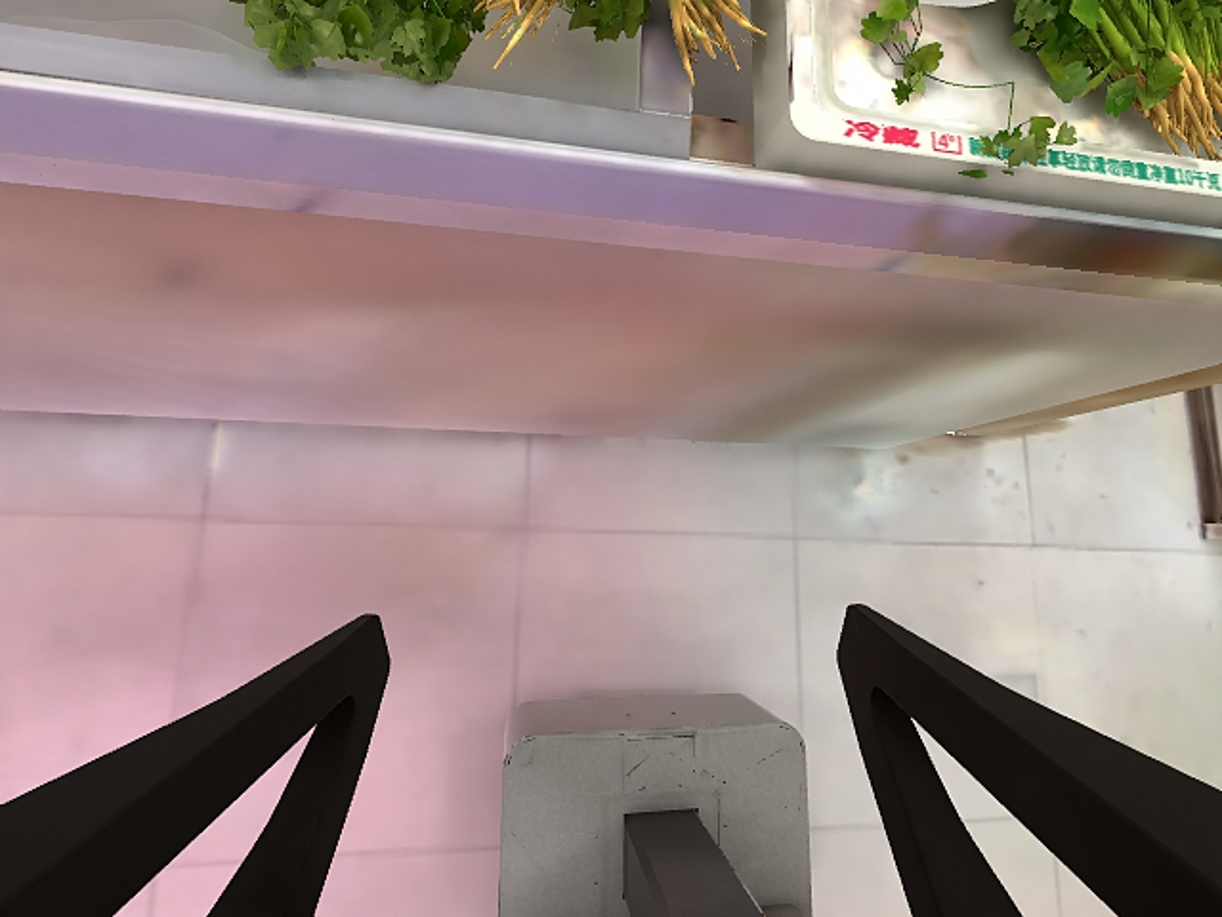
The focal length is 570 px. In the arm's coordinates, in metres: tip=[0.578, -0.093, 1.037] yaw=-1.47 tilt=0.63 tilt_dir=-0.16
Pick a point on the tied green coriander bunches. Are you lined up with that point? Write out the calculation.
Tied green coriander bunches: at (686, 27)
Going straight down, the gripper lands at: (524, 548)
Offset right in the picture ≈ 0.075 m
Offset up in the picture ≈ 0.320 m
Picture right, in the arm's axes = (cos(yaw), sin(yaw)) = (cos(-1.47), sin(-1.47)) = (0.101, -0.995)
Picture up, in the arm's axes = (-sin(yaw), cos(yaw)) = (0.995, 0.101)
Move = offset right × picture right + offset up × picture up = 0.075 × (0.101, -0.995) + 0.320 × (0.995, 0.101) = (0.326, -0.042) m
Target = tip + move = (0.578, -0.093) + (0.326, -0.042) = (0.904, -0.135) m
Distance to move = √(0.326² + (-0.042)²) = 0.329 m
Lined up (within 0.02 m)? 0.329 ≥ 0.02, so no
